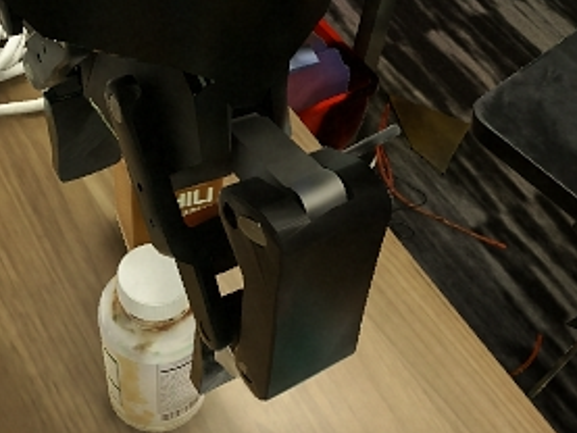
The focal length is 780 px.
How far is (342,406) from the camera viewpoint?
0.36 meters

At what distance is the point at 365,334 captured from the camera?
38.5cm

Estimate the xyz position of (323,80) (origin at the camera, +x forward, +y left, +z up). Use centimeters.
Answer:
(153.2, -7.0, 26.6)

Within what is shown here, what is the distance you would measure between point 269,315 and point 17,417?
0.23m

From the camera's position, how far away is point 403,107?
203.8 centimetres

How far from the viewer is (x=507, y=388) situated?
0.38m

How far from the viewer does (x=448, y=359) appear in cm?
38.3

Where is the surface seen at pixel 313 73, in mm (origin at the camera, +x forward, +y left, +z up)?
(1527, -50, 276)

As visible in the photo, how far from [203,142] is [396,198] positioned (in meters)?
1.72

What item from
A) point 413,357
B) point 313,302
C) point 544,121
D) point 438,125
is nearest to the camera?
point 313,302

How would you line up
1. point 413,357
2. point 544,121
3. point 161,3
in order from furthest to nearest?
point 544,121
point 413,357
point 161,3

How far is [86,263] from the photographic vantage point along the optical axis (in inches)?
15.35

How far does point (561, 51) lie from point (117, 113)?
54.9 centimetres

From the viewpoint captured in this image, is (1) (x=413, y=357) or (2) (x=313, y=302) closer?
(2) (x=313, y=302)

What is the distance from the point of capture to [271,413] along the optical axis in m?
0.35

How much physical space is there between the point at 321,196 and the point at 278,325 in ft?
0.09

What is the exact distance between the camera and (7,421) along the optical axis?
337 mm

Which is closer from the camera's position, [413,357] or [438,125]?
[413,357]

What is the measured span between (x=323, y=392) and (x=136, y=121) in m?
0.23

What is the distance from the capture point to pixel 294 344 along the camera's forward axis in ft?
0.54

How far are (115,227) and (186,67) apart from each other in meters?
0.27

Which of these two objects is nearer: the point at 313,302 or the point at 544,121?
the point at 313,302

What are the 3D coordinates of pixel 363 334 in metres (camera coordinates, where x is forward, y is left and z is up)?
(0.385, -0.038, -0.059)
